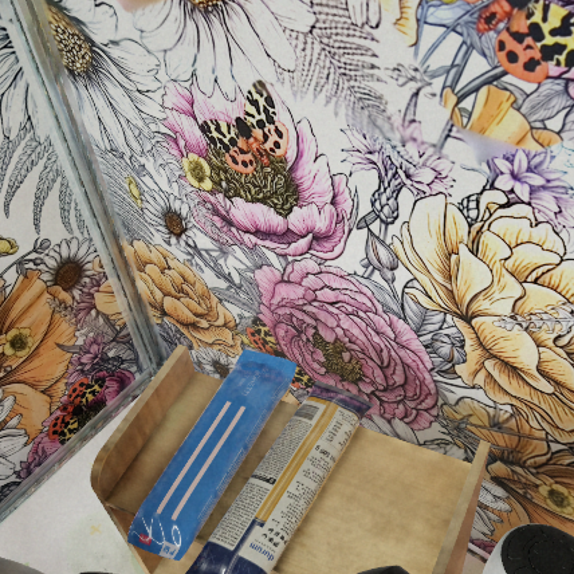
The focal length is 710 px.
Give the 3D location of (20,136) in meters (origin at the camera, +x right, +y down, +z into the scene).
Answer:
(-0.392, -0.220, 1.098)

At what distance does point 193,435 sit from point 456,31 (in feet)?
1.640

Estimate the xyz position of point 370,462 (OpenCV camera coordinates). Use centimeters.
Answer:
(9.7, 20.2, 79.9)

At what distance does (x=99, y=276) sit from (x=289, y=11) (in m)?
0.723

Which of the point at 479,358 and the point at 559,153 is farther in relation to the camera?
the point at 479,358

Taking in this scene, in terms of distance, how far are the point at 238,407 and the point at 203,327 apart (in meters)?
0.516

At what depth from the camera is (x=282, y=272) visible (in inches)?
40.87

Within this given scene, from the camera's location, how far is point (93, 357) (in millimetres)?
1402

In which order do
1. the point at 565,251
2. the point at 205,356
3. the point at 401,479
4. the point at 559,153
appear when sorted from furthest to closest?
1. the point at 205,356
2. the point at 401,479
3. the point at 565,251
4. the point at 559,153

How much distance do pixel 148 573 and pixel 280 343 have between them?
41.4 centimetres

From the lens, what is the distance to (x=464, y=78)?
2.179 feet

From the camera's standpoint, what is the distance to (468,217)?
0.751m

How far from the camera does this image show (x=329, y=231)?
91.3 cm

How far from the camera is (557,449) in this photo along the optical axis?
87.1cm

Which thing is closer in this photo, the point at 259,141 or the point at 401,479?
the point at 401,479

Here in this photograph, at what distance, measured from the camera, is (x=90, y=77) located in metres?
1.053

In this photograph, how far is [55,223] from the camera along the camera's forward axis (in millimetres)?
1208
